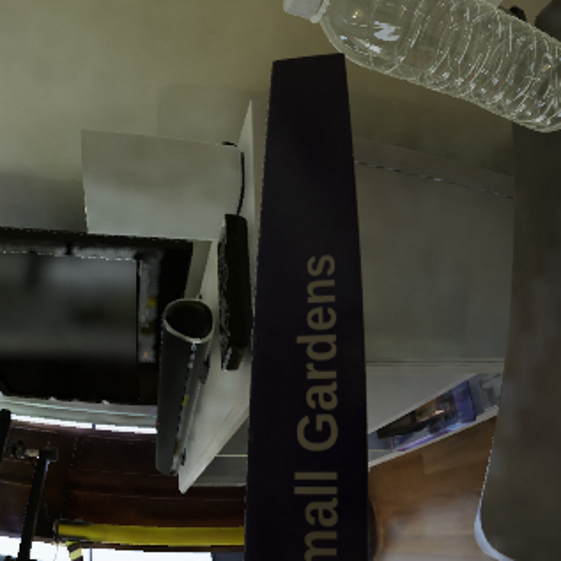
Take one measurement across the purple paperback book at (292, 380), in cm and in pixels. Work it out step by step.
Actual size ~ 2.6 cm
Edge pixels: (249, 380), (366, 380)
Apparent size = 366 - 249 = 117 px
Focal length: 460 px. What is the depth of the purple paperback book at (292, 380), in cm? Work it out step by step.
Depth = focal length * actual size / apparent size = 460 * 2.6 / 117 = 10.2 cm
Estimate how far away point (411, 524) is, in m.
1.168
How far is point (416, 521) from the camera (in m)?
1.147
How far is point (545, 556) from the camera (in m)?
0.220
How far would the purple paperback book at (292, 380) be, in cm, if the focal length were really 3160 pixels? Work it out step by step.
Depth = focal length * actual size / apparent size = 3160 * 2.6 / 117 = 70.2 cm
